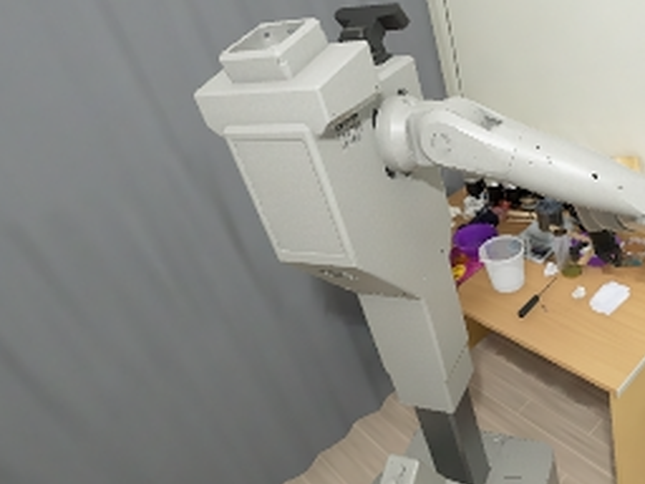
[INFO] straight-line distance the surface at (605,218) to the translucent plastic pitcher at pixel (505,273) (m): 0.54
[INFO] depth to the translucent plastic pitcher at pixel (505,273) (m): 1.57
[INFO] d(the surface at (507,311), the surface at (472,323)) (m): 0.98
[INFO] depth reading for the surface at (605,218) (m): 1.05
